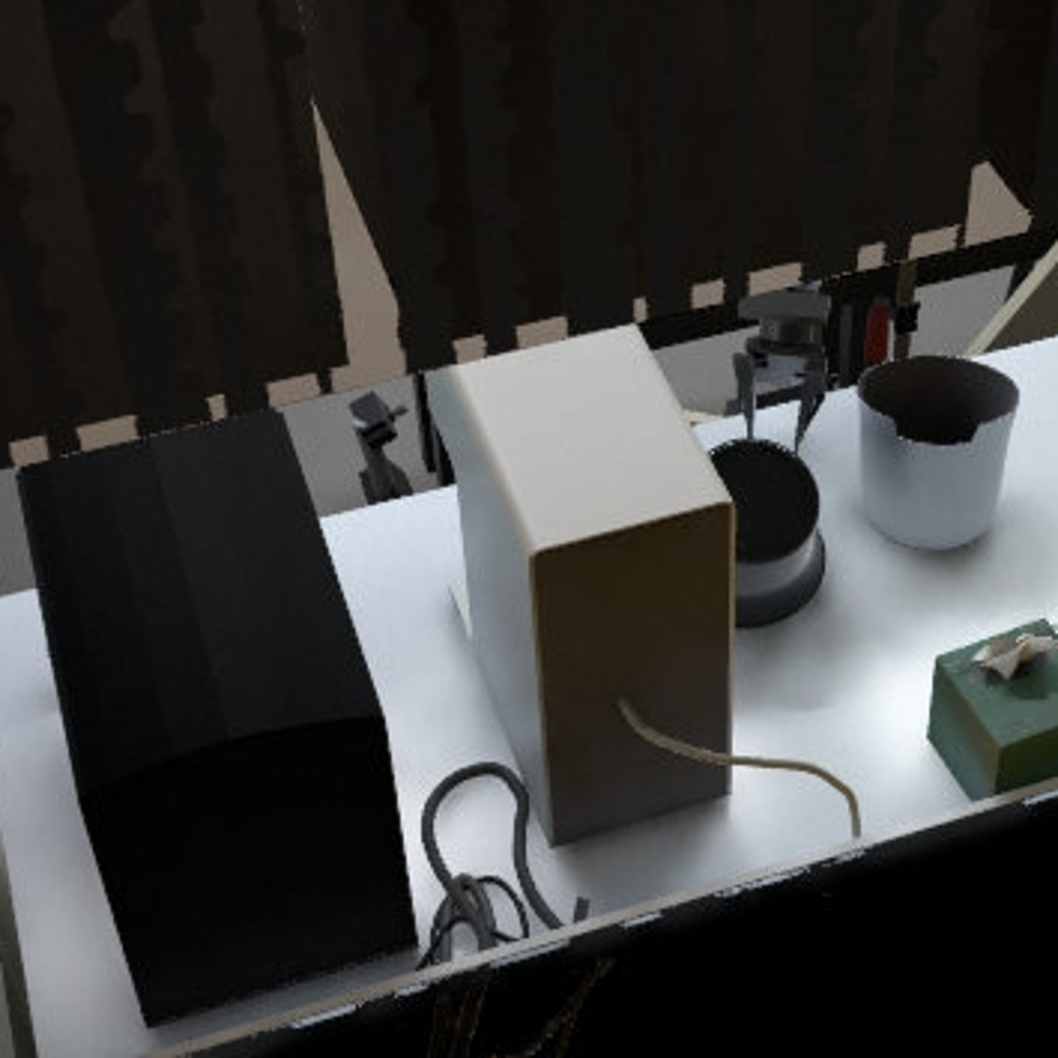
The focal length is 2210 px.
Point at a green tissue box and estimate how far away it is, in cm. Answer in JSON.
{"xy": [1020, 739], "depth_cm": 192.8}
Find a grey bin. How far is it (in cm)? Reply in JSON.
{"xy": [957, 464], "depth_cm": 217.1}
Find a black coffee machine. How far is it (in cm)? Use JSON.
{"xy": [258, 632], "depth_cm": 173.7}
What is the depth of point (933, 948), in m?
2.076
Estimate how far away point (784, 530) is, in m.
2.090
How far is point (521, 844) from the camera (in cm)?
197.2
